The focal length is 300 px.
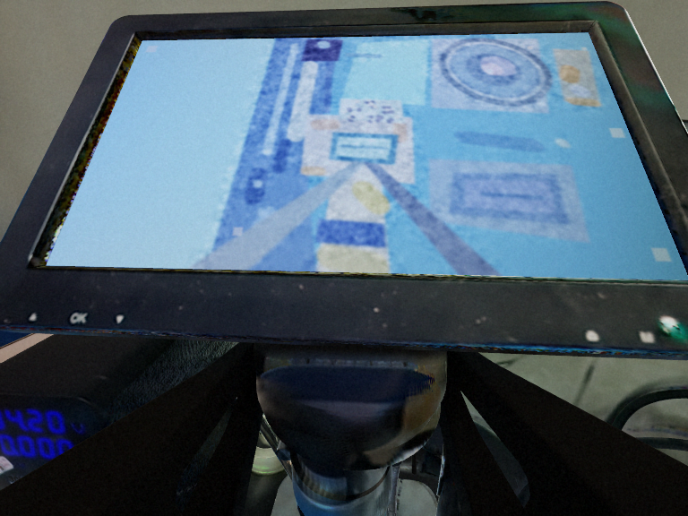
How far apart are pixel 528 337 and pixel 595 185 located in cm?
4.7

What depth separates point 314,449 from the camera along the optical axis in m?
0.07

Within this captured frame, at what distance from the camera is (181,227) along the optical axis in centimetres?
7.7

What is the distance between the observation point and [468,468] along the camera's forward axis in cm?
8.3

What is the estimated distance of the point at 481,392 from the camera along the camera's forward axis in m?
0.07

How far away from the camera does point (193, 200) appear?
80 mm

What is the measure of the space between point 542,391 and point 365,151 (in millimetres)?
72

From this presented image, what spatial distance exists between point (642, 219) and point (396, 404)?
75mm

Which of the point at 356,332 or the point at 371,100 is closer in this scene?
the point at 356,332

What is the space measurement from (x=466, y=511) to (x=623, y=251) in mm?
79

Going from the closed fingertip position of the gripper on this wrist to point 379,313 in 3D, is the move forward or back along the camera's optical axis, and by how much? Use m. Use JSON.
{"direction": "back", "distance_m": 0.050}

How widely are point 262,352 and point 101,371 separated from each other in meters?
0.15

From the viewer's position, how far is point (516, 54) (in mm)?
96

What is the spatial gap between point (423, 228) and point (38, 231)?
0.10 meters

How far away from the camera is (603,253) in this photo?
0.229 ft

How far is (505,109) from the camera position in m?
0.09

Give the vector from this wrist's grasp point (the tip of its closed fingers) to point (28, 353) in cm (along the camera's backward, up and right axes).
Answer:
(-7.1, -2.9, -19.9)

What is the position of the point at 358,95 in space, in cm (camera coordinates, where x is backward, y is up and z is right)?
(-9.2, 5.1, 0.5)

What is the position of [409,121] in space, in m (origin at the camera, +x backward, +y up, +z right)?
(-0.087, 0.040, 0.019)

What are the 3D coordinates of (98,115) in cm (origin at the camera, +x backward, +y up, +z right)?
(-9.0, 4.4, -7.5)

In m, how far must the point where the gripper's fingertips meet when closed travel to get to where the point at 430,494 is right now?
0.19

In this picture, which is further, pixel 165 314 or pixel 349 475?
pixel 349 475

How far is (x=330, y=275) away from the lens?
68mm

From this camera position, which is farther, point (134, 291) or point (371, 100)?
point (371, 100)

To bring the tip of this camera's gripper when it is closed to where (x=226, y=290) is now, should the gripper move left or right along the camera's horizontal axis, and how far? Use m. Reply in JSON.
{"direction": "left", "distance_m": 0.029}
